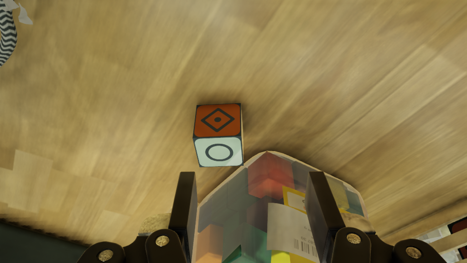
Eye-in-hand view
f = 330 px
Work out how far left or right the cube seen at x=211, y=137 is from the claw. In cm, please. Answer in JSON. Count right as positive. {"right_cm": -2.2}
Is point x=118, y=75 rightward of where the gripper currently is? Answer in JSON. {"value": false}
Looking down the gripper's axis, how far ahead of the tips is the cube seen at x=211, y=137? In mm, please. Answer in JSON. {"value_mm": 37}
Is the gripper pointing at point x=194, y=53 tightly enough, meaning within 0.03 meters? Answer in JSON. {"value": false}
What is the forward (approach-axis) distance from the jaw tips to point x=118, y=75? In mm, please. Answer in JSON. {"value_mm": 59}
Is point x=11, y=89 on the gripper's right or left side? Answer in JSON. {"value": "left"}
